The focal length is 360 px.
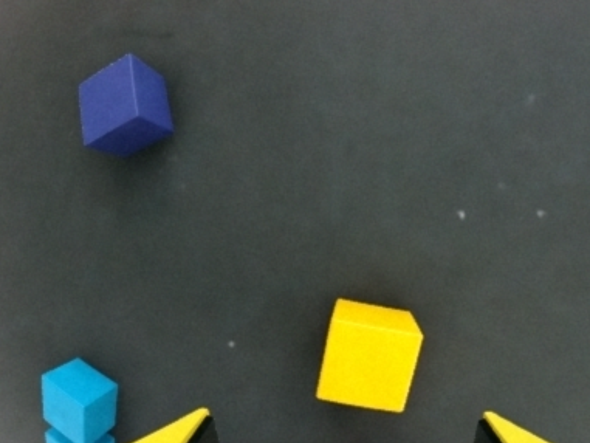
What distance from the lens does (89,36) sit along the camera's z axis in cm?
16.4

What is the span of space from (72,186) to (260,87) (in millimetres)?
113

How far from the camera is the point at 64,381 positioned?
0.459 feet

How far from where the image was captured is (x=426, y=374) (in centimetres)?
13.2

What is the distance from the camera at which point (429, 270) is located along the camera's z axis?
0.132m

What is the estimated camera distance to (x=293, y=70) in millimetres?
142

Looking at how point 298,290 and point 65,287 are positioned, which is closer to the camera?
point 298,290

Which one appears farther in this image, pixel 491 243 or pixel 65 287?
pixel 65 287

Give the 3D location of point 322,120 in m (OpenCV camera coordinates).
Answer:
(0.011, -0.041, 0.140)

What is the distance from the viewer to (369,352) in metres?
0.107

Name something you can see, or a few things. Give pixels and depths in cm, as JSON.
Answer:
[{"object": "yellow cube", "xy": [361, 364], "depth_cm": 10.8}, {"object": "blue-violet cube", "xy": [126, 93], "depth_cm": 12.4}, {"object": "blue cube", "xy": [76, 386], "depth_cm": 14.2}]

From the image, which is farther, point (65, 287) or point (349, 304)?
point (65, 287)

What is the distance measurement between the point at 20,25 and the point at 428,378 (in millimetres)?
335

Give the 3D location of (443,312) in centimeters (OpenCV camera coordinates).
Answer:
(5.9, 3.7, 13.1)

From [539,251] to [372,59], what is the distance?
0.109 metres

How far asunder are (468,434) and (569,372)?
56mm

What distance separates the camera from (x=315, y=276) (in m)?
0.140

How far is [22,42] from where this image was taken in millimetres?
178
